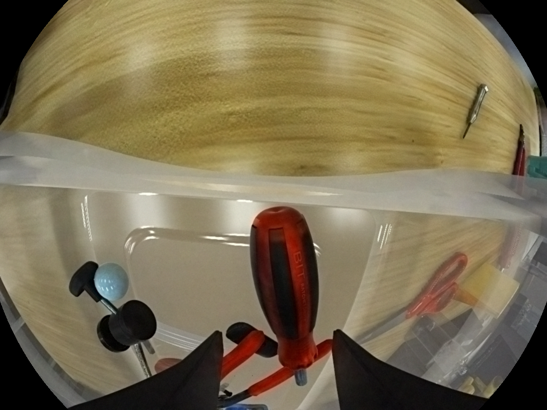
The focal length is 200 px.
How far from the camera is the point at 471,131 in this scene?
0.111 metres

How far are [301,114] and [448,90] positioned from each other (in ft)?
0.451

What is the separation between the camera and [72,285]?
7.2 centimetres

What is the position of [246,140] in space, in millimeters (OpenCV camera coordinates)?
(-13, -32, 95)

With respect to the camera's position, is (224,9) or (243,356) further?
(243,356)

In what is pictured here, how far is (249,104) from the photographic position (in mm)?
91

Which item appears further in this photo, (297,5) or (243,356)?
(243,356)

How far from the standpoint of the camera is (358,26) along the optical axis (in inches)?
3.26

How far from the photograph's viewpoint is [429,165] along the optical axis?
0.112 m

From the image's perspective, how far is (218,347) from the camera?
0.208 ft

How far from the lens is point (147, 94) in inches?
3.20

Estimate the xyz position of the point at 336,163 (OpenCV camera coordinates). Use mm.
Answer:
(34, -23, 104)

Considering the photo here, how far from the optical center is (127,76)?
0.249ft

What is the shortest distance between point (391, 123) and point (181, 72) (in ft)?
0.408

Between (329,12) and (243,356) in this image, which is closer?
(329,12)

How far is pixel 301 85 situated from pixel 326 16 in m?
0.056

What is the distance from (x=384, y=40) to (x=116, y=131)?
17.6 cm

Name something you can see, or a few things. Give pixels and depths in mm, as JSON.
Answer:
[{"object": "threaded rod", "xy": [137, 347], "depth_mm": 110}, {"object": "red handled pliers", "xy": [256, 336], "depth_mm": 105}, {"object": "small light blue ball", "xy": [117, 281], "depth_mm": 84}]
